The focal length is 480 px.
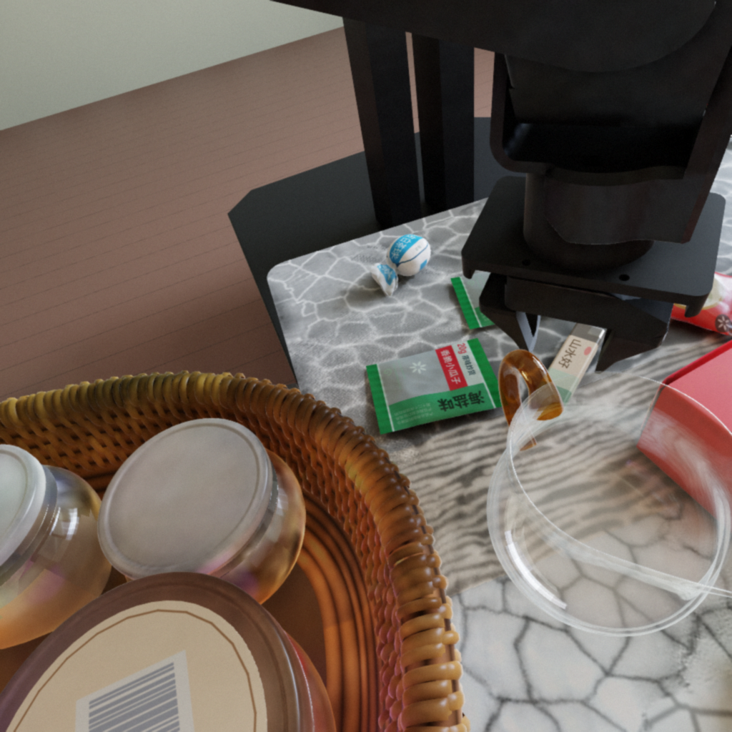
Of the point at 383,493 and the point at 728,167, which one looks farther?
the point at 728,167

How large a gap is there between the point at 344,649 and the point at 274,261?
0.66 meters

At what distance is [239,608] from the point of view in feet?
0.51

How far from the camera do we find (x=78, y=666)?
0.493 feet

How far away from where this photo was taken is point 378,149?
26.89 inches

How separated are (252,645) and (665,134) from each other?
0.718ft

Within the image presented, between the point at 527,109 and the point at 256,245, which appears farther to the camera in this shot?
the point at 256,245

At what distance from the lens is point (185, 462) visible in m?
0.22

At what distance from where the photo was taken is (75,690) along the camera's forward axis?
146mm

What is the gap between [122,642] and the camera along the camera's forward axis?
0.15 metres

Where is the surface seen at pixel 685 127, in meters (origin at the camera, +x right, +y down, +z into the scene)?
(0.103, -0.077, 0.156)

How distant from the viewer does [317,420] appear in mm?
233

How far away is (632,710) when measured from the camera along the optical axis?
20.4cm

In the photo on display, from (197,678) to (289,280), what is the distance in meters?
0.35

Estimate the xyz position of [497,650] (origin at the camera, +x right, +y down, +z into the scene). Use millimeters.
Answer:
(62, 134, 227)

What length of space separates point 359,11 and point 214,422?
174 millimetres

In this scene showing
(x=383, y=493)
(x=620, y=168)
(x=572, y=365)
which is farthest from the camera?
(x=572, y=365)
